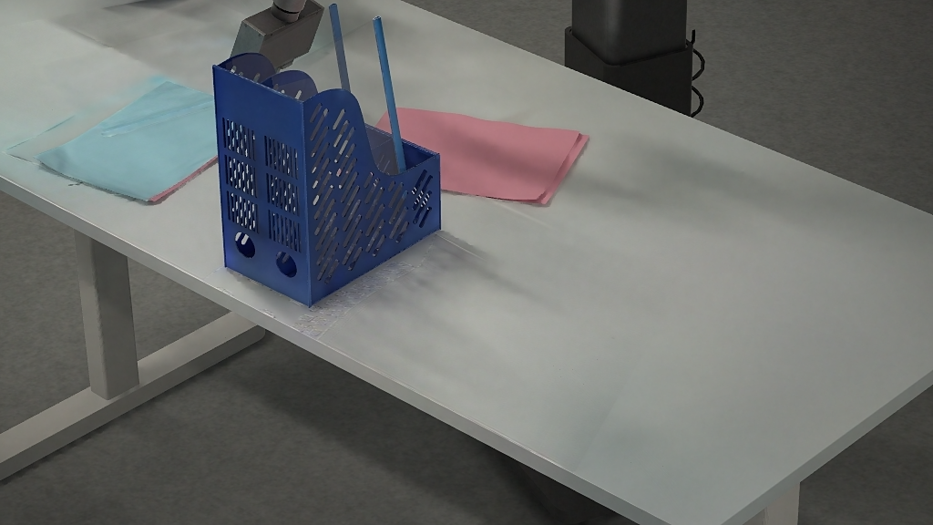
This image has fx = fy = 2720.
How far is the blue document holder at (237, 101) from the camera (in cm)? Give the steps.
Physical size ≈ 31.0 cm
Edge pixels: (219, 184), (439, 170)
Size in the image = √((439 − 219)² + (184 − 170)²) = 220 px
Distance from the camera = focal length × physical size / size in the image = 2720 × 31.0 / 220 = 383.3 cm
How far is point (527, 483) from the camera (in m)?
4.524
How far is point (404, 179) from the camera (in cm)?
369.7
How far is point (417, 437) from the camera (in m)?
4.682
